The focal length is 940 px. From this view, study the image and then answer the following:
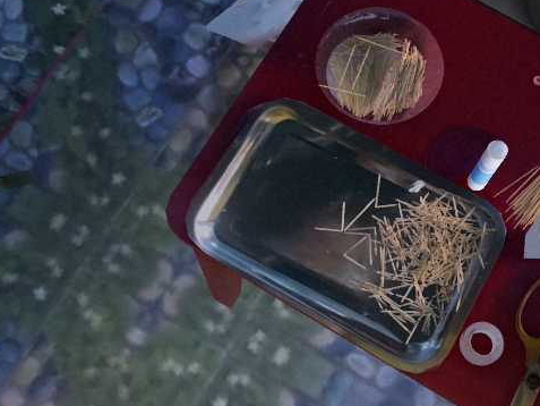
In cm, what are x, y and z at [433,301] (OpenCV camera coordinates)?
(17.8, 10.7, 102.2)

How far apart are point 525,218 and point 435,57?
21.1 centimetres

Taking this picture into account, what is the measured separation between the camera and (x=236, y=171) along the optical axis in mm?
1064

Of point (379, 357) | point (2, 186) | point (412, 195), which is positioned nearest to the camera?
point (379, 357)

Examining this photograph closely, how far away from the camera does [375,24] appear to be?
110.9 cm

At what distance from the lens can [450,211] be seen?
1.05m

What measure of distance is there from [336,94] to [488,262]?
25.8 centimetres

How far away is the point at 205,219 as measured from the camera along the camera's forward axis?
104.6cm

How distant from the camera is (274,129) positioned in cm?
108.1

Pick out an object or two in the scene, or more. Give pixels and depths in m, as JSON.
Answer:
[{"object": "metal tray", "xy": [311, 150], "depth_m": 1.074}, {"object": "scissors", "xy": [532, 383], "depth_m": 0.989}, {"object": "tape roll", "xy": [465, 349], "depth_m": 0.992}]

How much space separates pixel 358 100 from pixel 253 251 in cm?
21.5

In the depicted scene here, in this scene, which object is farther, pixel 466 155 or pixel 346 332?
pixel 466 155

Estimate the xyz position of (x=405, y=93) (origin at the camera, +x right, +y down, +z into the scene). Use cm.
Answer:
(15.7, -12.6, 108.1)

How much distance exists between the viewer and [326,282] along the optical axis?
3.370 feet

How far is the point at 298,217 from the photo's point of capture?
3.444ft

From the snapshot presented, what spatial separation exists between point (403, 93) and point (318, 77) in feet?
0.33

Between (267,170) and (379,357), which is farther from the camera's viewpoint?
(267,170)

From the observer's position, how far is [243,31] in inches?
63.58
